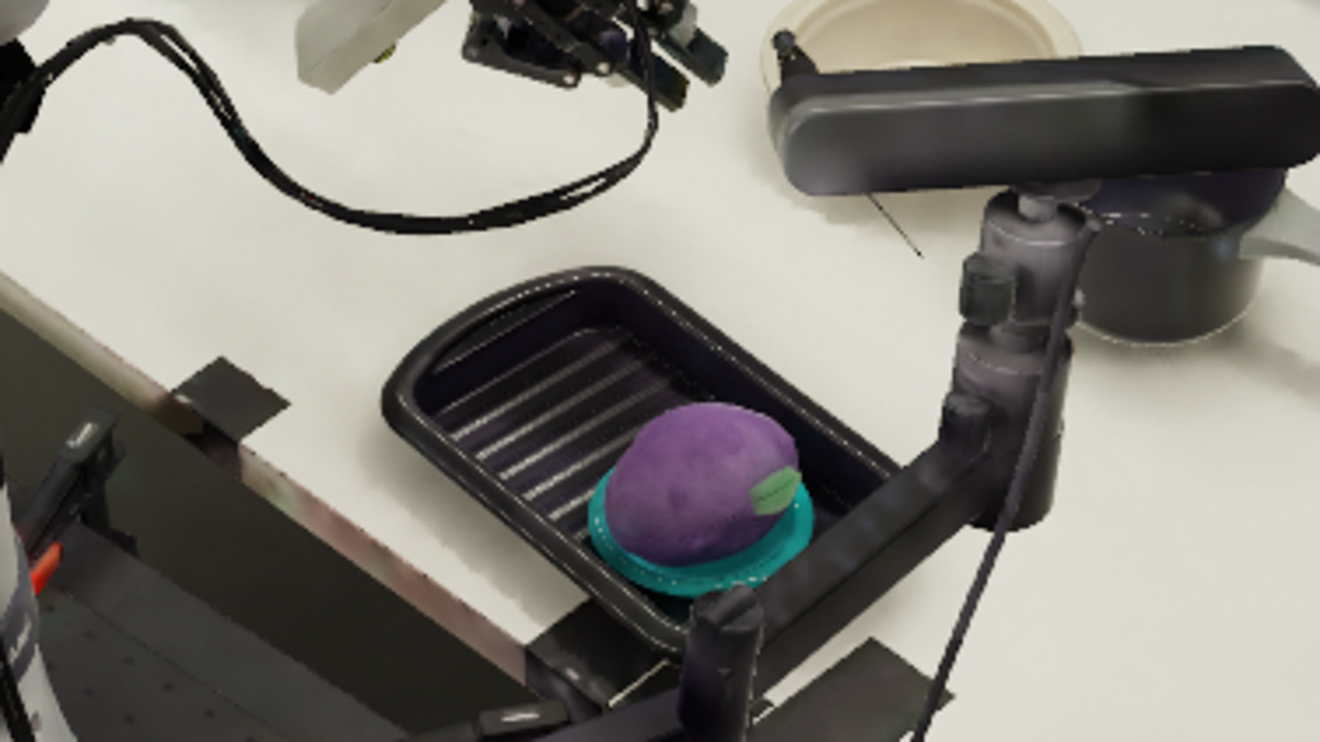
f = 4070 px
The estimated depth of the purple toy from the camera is 1.76 m.
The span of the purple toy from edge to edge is 0.07 m.
